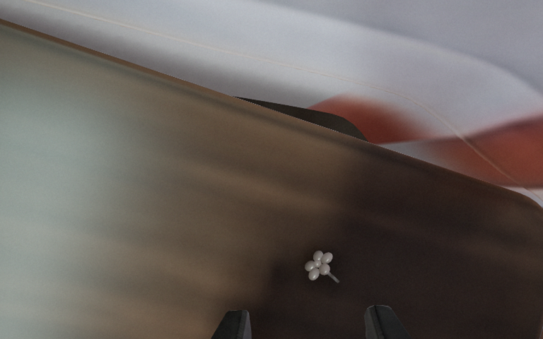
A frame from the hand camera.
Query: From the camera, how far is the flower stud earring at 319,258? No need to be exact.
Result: Maybe 14 cm.
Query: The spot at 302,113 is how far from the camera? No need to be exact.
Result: Depth: 91 cm.
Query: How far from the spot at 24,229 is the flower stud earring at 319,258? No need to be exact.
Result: Straight line: 9 cm.
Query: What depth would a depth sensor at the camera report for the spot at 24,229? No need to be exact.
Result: I'd say 13 cm.
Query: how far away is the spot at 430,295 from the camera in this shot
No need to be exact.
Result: That's 16 cm.
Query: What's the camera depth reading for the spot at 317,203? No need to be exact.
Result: About 15 cm from the camera.
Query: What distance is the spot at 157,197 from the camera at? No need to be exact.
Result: Roughly 14 cm.
